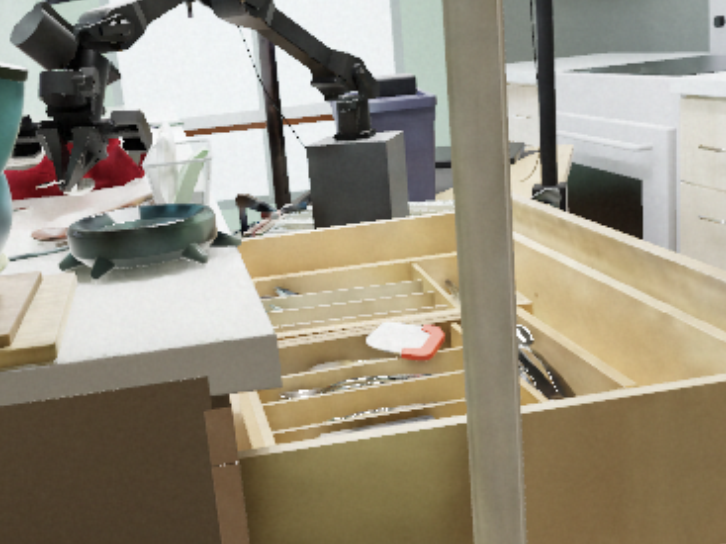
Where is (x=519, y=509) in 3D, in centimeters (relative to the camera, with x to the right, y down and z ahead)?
(8.7, 13.2, 54.5)

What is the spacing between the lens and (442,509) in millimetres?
679

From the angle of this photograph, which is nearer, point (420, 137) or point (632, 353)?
point (632, 353)

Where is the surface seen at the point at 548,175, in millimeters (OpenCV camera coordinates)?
(388, -202, 2074)

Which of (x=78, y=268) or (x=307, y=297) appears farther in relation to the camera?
(x=307, y=297)

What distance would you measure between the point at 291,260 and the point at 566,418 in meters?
0.76

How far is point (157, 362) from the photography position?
581 mm

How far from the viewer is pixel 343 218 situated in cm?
167.4

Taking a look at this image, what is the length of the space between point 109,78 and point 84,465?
2.698ft

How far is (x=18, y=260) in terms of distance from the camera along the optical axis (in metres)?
0.89

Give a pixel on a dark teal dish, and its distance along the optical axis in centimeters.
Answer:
(177, 228), 78.9 centimeters

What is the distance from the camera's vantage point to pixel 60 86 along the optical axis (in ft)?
3.76

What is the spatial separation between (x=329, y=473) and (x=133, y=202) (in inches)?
21.96

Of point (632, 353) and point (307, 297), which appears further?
point (307, 297)

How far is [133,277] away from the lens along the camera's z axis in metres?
0.78

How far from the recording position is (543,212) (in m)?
1.16

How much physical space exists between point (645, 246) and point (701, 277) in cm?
10.9

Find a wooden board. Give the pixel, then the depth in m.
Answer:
(42, 321), 0.621 m

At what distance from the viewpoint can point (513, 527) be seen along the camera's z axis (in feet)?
1.83
